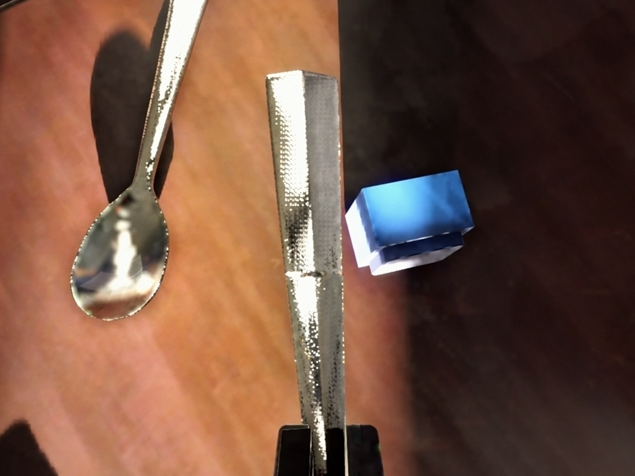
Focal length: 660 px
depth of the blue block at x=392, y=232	20.3 centimetres
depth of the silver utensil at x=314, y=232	15.8 centimetres
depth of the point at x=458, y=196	20.8 centimetres
